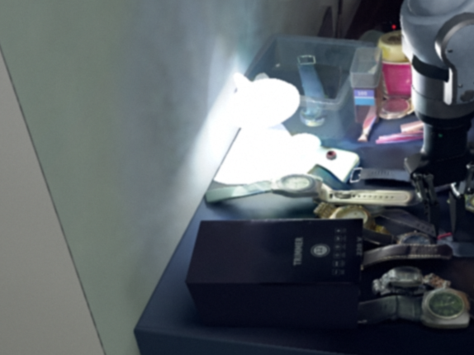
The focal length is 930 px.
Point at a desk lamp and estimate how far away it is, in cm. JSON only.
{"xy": [258, 101], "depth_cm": 122.0}
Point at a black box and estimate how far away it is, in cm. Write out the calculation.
Position in the image: (292, 287)
Edge pixels: (187, 273), (360, 273)
Apparent size = 360 - 187 = 173 px
Physical size ~ 19.5 cm
Depth = focal length * physical size / apparent size = 930 * 19.5 / 173 = 104.8 cm
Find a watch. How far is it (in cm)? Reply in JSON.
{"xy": [445, 312], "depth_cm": 104.1}
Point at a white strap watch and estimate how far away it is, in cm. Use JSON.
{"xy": [282, 185], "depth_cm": 121.1}
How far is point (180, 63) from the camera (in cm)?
117.9
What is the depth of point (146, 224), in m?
1.129
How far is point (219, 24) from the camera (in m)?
1.292
